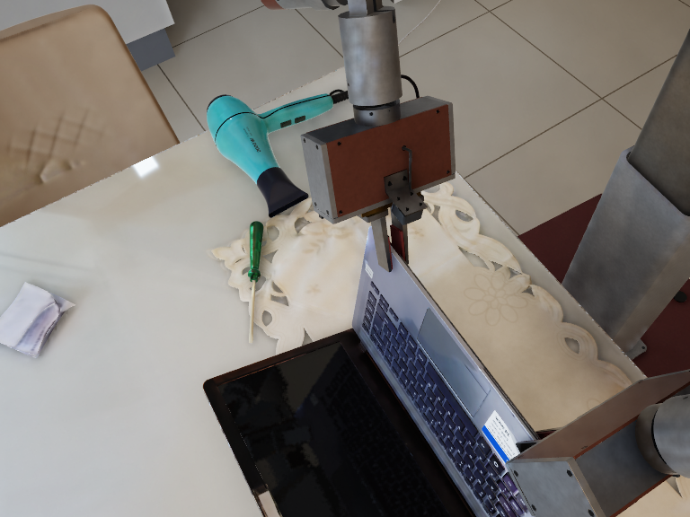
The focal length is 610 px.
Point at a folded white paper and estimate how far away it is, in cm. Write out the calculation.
Position in the image: (21, 321)
Edge pixels: (11, 348), (50, 292)
Size in the image = sqrt((50 - 11)^2 + (348 - 292)^2) = 68 px
Actual size: about 9.8 cm
Distance from the camera = focal length * actual size / size in the image = 610 * 9.8 / 68 = 87.9 cm
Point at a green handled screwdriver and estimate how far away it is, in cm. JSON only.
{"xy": [255, 251], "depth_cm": 95.0}
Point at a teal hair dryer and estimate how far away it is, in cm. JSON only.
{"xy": [258, 156], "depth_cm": 98.6}
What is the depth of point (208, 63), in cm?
237.4
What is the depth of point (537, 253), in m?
1.449
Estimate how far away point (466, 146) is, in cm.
205.0
